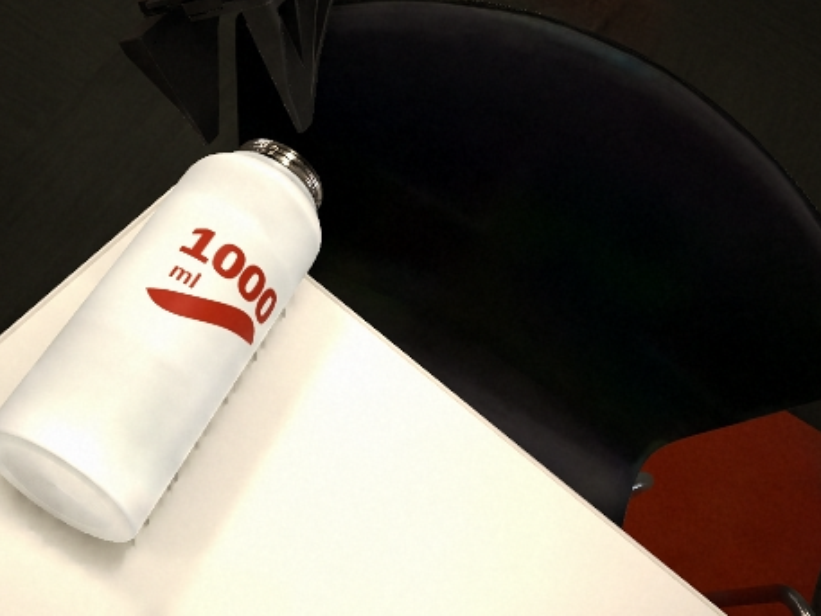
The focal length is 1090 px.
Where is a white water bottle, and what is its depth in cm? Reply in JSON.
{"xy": [196, 297], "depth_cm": 54.7}
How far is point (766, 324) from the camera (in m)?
0.744
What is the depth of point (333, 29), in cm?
71.9
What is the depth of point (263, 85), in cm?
76.3
